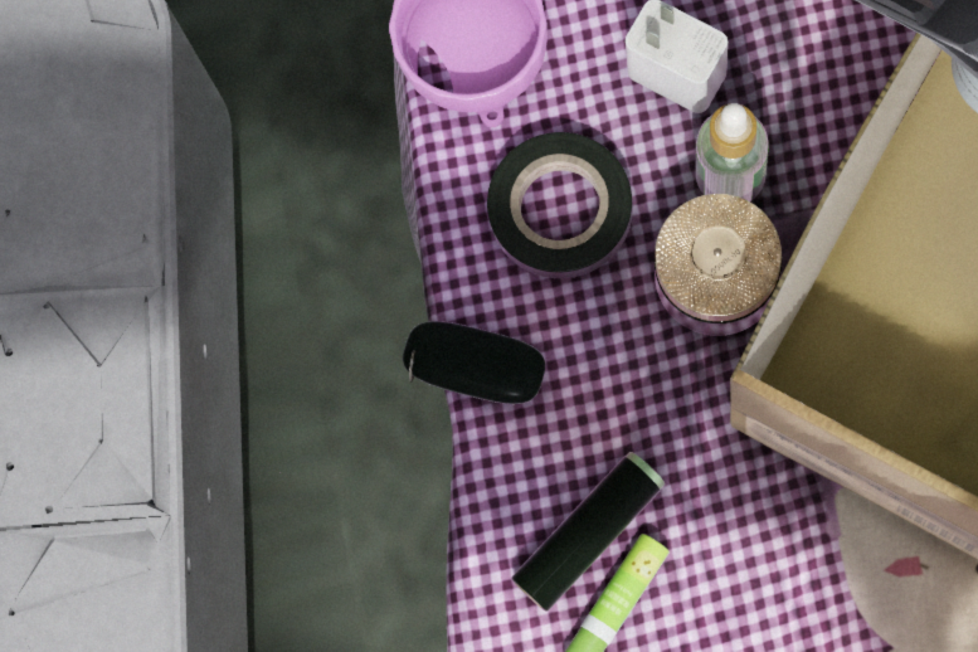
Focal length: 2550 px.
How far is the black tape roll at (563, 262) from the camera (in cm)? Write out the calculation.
True span ≈ 6.5 cm
Edges: (560, 132), (560, 278)
Apparent span = 278 - 132 = 146 px
Depth = focal length · true span / apparent span = 2550 · 6.5 / 146 = 113.5 cm
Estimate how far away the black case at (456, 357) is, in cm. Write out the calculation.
True span ≈ 6.1 cm
Edges: (405, 345), (542, 378)
Apparent span = √((542 - 405)² + (378 - 345)²) = 141 px
Depth = focal length · true span / apparent span = 2550 · 6.1 / 141 = 110.3 cm
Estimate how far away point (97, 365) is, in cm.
132.1
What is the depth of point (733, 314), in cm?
107.3
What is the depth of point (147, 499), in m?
1.305
